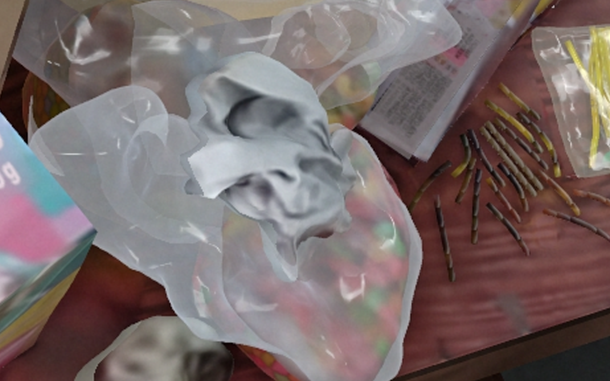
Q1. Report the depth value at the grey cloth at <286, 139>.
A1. approximately 2.03 metres

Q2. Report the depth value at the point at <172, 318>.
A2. approximately 2.04 metres

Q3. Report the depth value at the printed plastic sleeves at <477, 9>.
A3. approximately 2.22 metres

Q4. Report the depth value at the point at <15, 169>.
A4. approximately 1.92 metres

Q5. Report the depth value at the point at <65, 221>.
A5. approximately 1.92 metres

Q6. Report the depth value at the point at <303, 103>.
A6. approximately 2.04 metres

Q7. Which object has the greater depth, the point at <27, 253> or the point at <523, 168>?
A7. the point at <523, 168>

